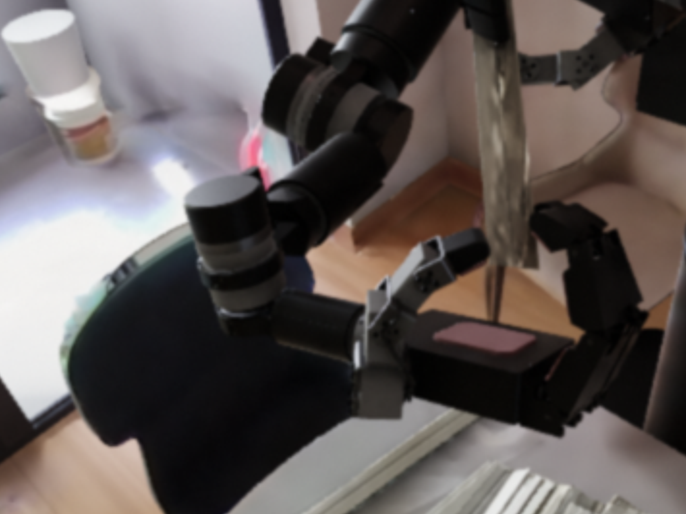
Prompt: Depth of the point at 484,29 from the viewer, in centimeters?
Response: 60.9 cm

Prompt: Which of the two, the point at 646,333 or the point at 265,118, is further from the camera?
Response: the point at 646,333

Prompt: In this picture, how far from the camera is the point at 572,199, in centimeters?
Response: 188.0 cm

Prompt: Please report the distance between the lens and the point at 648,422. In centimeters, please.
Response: 119.4 cm

